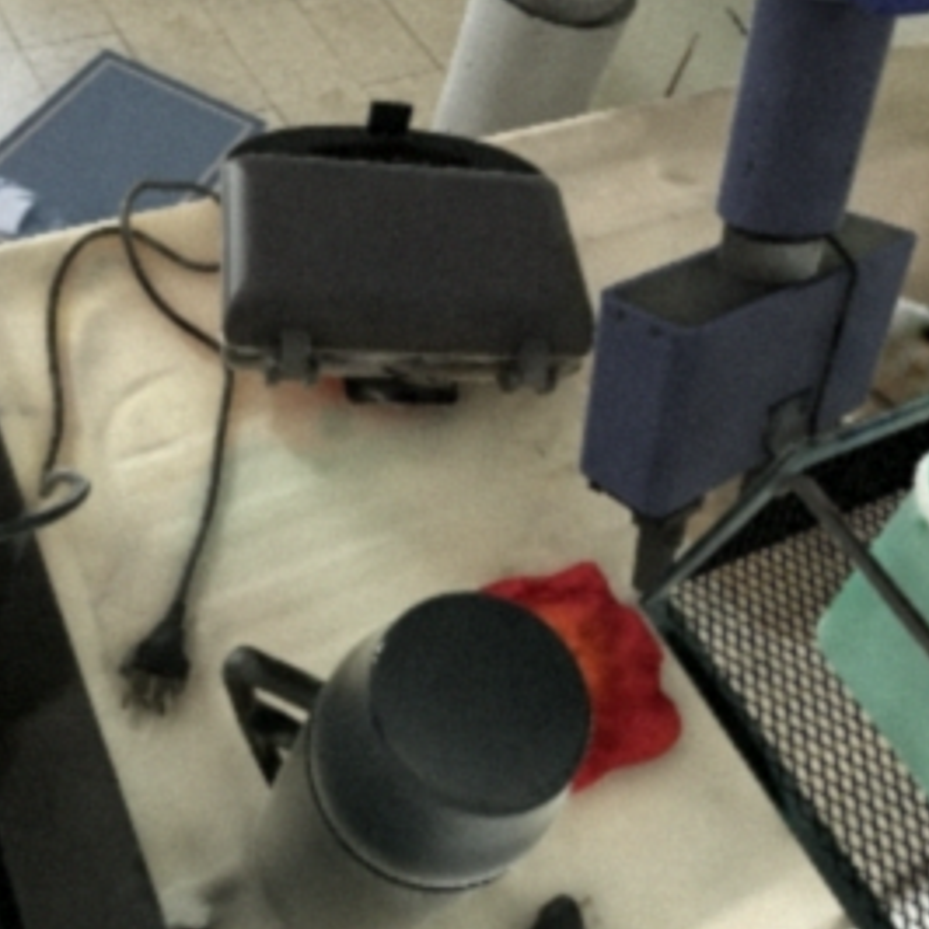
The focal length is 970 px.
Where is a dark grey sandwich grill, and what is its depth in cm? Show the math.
Location: (434, 270)
Opposite edges: (220, 259), (575, 251)
Apparent size = √((575 − 220)² + (259 − 251)²) = 355 px
Actual size ≈ 21.6 cm
Depth = focal length × actual size ÷ apparent size = 970 × 21.6 ÷ 355 = 59.0 cm
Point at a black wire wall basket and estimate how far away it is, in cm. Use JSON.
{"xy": [822, 480], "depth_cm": 21.0}
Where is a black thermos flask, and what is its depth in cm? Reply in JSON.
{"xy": [305, 871], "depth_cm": 35.5}
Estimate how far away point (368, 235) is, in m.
0.574
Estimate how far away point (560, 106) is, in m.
1.011
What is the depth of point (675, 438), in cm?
36.7
